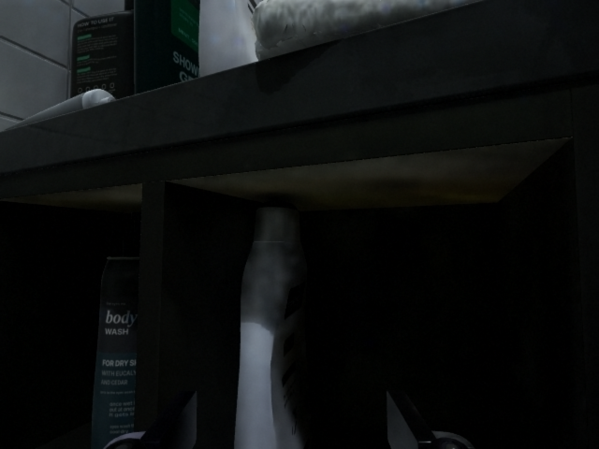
<question>depth of the white bottle @ (264, 352)
(in centimetres)</question>
<answer>20.8</answer>
<question>What's the depth to the point at (359, 226) in centimetres?</question>
<answer>34.1</answer>
<question>As seen in the photo, which lies farther from the camera: the point at (597, 183) or the point at (555, 436)?</question>
<answer>point at (555, 436)</answer>
<question>Straight-line distance, the white bottle @ (264, 352) to the point at (224, 354) in centimetres?</question>
<answer>4.8</answer>
<question>does the point at (343, 172) exceed 7 centimeters in distance from the camera
(yes/no)</question>
<answer>Yes.</answer>
